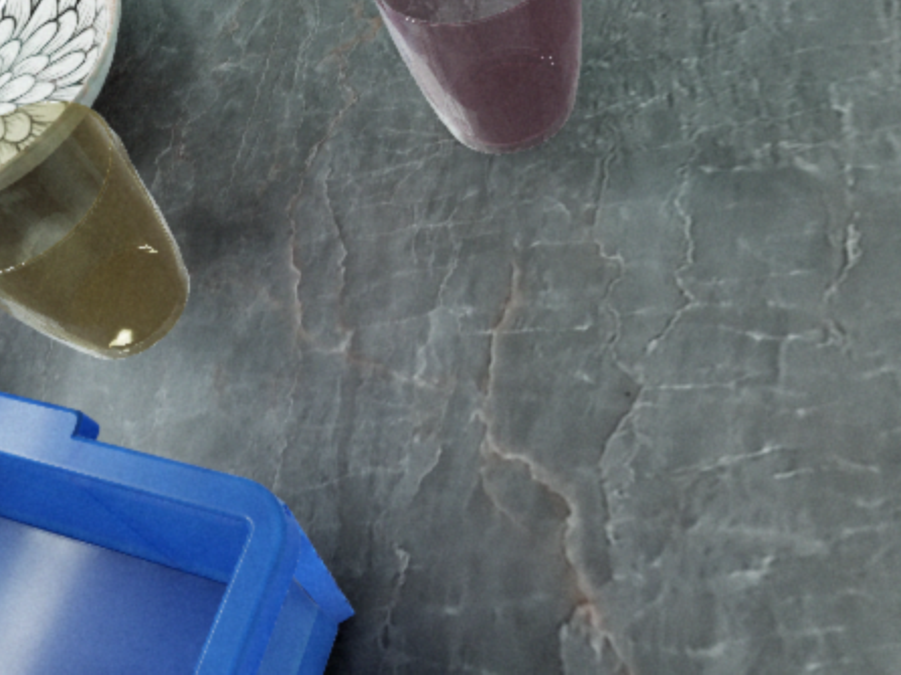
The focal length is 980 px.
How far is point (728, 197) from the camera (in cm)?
38.7
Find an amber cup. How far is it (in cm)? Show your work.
Pixel: (41, 176)
Opposite edges: (10, 314), (125, 149)
Size in pixels = sqrt((125 - 10)**2 + (314 - 149)**2) = 201 px
Physical size ~ 7.8 cm
Distance from the camera = focal length * physical size / size in pixels = 980 * 7.8 / 201 = 38.0 cm
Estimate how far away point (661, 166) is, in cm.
40.4
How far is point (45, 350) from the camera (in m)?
0.446
